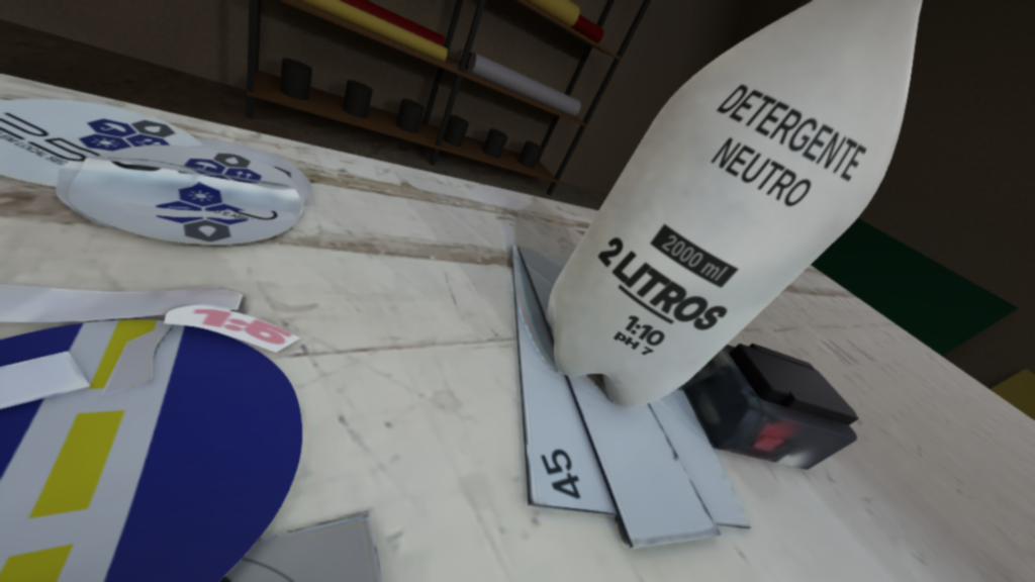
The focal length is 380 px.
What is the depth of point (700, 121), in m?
0.176
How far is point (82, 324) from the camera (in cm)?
16.9
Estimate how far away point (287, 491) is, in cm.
15.3
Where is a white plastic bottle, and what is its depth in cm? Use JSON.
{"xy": [802, 108], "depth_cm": 15.5}
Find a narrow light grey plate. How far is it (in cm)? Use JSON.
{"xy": [641, 453], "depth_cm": 24.5}
